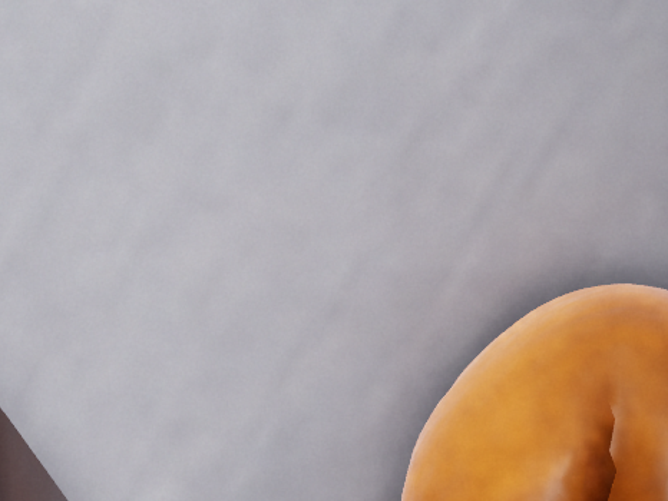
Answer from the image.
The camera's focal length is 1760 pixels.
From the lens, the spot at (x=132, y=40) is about 0.08 m away.
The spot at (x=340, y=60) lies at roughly 0.08 m from the camera.
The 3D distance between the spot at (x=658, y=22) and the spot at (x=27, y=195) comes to 0.03 m.
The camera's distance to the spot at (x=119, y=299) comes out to 0.09 m.
